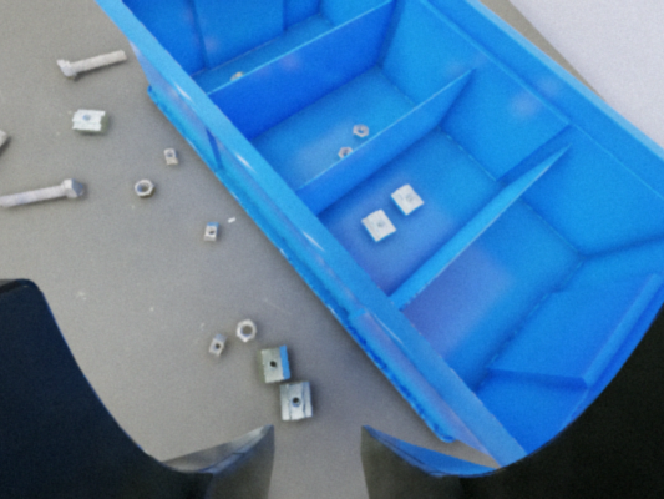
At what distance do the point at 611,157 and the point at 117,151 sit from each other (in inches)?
13.40

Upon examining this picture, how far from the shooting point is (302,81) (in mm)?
222

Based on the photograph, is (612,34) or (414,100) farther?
(612,34)

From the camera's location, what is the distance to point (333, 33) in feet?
0.68

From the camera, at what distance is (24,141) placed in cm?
20.4

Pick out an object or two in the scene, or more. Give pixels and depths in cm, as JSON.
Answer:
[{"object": "silver screw", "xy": [72, 190], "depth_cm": 18.9}, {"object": "square nut", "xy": [87, 117], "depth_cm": 21.2}]

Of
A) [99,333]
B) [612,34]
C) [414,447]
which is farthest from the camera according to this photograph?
[612,34]

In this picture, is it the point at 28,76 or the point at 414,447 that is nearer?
the point at 414,447

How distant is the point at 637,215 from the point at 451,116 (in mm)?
141

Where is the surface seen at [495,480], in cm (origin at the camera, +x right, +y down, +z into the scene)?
(2.1, 3.0, 3.9)

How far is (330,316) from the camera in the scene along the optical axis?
0.668 feet

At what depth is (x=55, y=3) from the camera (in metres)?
0.25

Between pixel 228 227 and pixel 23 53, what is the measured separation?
9.27 inches

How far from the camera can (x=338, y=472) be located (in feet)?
0.57

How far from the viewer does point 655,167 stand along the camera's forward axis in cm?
18.4

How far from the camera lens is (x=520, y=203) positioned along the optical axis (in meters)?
0.26

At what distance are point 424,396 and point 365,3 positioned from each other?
302 mm

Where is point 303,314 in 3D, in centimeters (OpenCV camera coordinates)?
(-2.1, 4.5, 20.1)
